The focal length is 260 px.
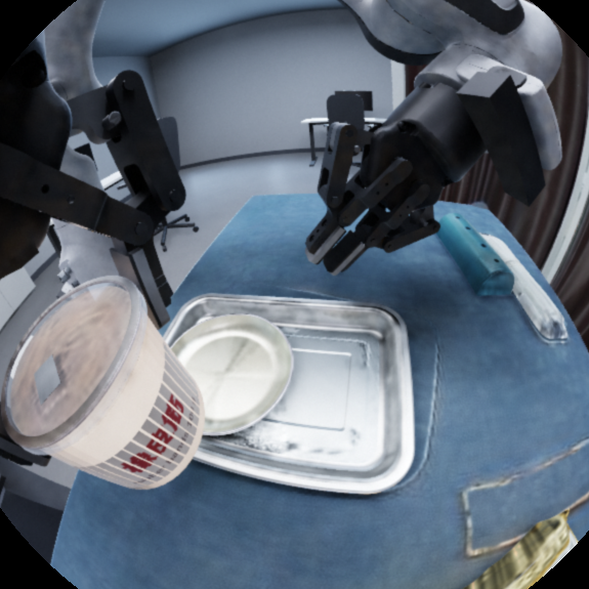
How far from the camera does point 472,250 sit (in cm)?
29.2

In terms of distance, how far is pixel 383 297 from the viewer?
0.959 feet

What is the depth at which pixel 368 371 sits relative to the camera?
0.728 feet

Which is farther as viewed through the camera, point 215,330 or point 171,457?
point 215,330

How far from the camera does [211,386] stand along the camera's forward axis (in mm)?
224

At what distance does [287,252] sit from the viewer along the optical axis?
1.271 ft

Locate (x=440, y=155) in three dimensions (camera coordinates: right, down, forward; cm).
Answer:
(9.8, -9.4, 13.4)

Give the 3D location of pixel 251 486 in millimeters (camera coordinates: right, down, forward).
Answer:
(-34, 146, 156)

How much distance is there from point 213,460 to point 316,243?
0.599ft

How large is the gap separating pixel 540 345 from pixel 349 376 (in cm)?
24.2

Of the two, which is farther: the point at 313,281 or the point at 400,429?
the point at 313,281

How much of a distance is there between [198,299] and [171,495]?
0.216 metres

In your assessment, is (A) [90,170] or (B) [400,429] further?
(A) [90,170]

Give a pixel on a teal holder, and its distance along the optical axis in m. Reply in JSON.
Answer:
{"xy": [499, 276], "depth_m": 0.248}

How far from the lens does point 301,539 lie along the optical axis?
0.121 meters

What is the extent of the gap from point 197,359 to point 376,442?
0.624 feet

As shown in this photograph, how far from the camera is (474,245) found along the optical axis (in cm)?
29.3

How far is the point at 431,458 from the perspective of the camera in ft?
0.497
